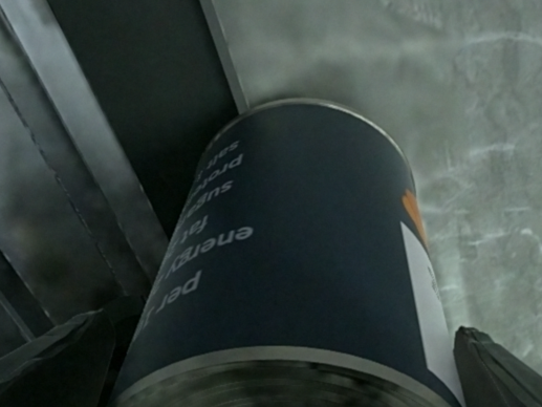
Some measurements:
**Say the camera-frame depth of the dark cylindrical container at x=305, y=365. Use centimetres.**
9 cm

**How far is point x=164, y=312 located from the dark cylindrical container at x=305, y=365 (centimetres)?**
4 cm

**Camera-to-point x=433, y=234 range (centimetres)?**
25 cm

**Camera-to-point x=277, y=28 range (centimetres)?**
18 cm

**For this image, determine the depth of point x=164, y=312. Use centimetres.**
12 cm

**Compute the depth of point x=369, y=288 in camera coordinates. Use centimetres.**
11 cm

